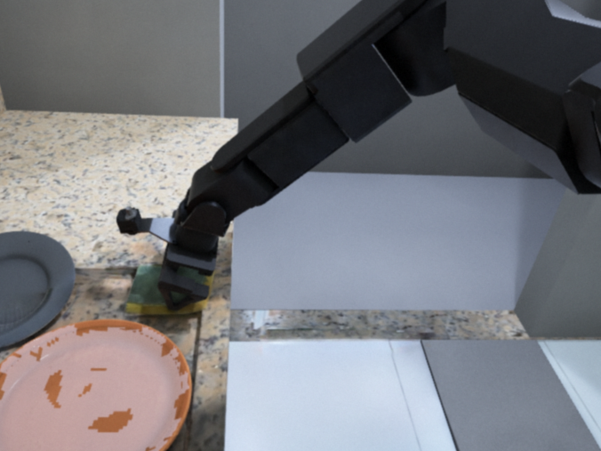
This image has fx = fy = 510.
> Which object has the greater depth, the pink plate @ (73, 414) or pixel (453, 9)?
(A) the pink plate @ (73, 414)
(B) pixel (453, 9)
A
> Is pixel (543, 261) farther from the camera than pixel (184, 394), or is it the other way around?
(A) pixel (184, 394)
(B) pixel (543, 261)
B
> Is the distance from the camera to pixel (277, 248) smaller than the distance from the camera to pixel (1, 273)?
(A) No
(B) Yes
A
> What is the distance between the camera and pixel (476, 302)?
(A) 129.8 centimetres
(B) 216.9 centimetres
B
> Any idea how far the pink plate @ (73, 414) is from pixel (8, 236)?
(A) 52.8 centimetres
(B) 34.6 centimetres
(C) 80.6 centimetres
B
